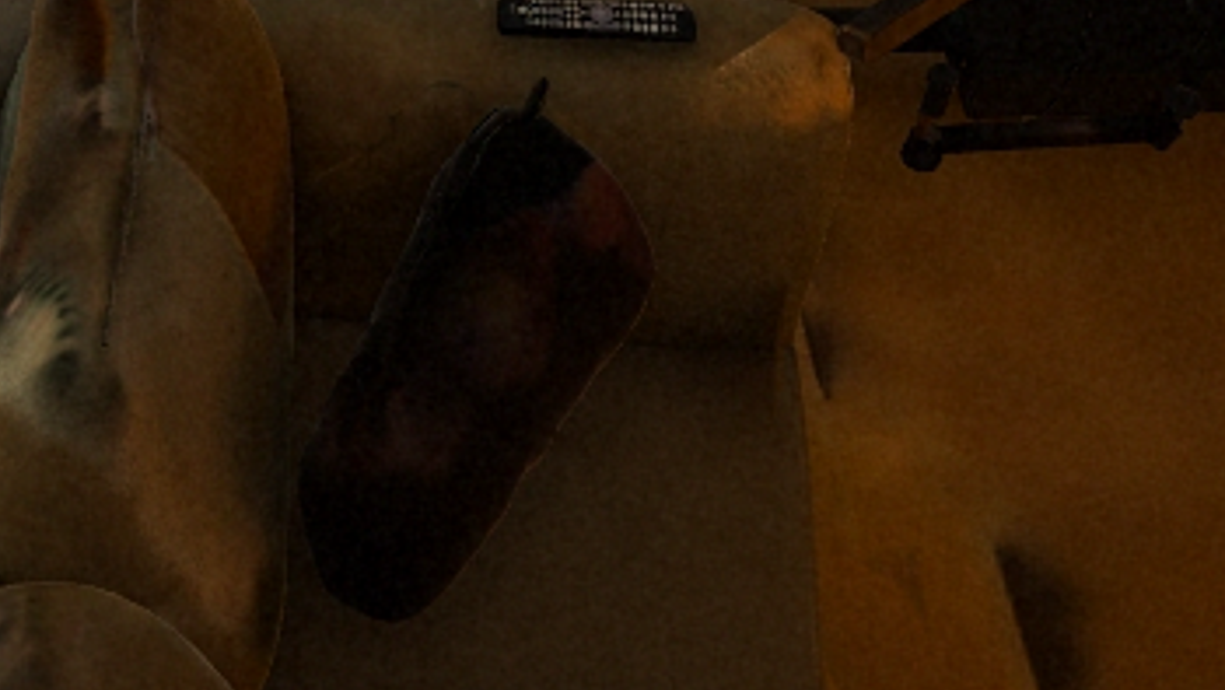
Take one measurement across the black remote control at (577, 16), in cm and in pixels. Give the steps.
Physical size ≈ 20.9 cm
Opposite edges: (497, 14), (695, 21)
Apparent size = sqrt((695 - 497)^2 + (21 - 14)^2) = 198 px
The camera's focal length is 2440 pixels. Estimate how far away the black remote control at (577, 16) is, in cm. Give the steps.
Depth = focal length * physical size / apparent size = 2440 * 20.9 / 198 = 257.6 cm
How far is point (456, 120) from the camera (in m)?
2.51
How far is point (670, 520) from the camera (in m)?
2.50
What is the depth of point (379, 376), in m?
2.21
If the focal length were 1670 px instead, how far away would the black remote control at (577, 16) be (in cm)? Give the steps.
Depth = focal length * physical size / apparent size = 1670 * 20.9 / 198 = 176.3 cm
